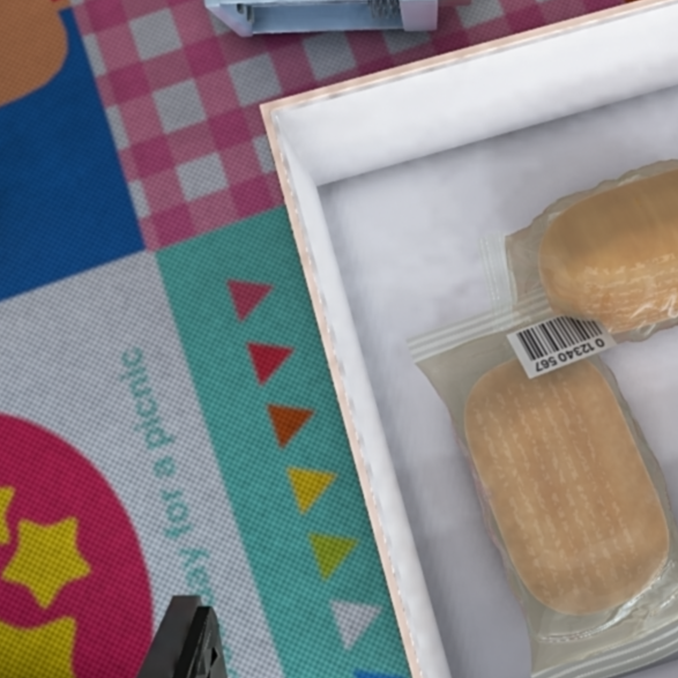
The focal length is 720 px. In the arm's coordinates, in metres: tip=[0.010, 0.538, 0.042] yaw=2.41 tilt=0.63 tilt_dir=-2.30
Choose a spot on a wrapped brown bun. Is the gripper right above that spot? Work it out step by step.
Wrapped brown bun: pixel (571, 433)
Spot straight below the gripper: (458, 524)
Offset right in the image ≈ 0.031 m
Offset up in the image ≈ 0.030 m
Image right, in the arm's axes = (cos(yaw), sin(yaw)) = (cos(2.41), sin(2.41)) = (-0.744, 0.668)
Image up, in the arm's axes = (-sin(yaw), cos(yaw)) = (-0.668, -0.744)
Move = offset right × image right + offset up × image up = 0.031 × (-0.744, 0.668) + 0.030 × (-0.668, -0.744) = (-0.043, -0.002) m
Target = tip + move = (0.010, 0.538) + (-0.043, -0.002) = (-0.033, 0.536) m
Length of the move = √((-0.043)² + (-0.002)²) = 0.043 m
Lined up (within 0.02 m)? 0.043 ≥ 0.02, so no
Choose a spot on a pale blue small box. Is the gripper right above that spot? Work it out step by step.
Pale blue small box: pixel (321, 5)
Spot straight below the gripper: (458, 524)
Offset right in the image ≈ -0.048 m
Offset up in the image ≈ 0.181 m
Image right, in the arm's axes = (cos(yaw), sin(yaw)) = (cos(2.41), sin(2.41)) = (-0.744, 0.668)
Image up, in the arm's axes = (-sin(yaw), cos(yaw)) = (-0.668, -0.744)
Move = offset right × image right + offset up × image up = -0.048 × (-0.744, 0.668) + 0.181 × (-0.668, -0.744) = (-0.085, -0.167) m
Target = tip + move = (0.010, 0.538) + (-0.085, -0.167) = (-0.075, 0.371) m
Length of the move = √((-0.085)² + (-0.167)²) = 0.187 m
Lined up (within 0.02 m)? 0.187 ≥ 0.02, so no
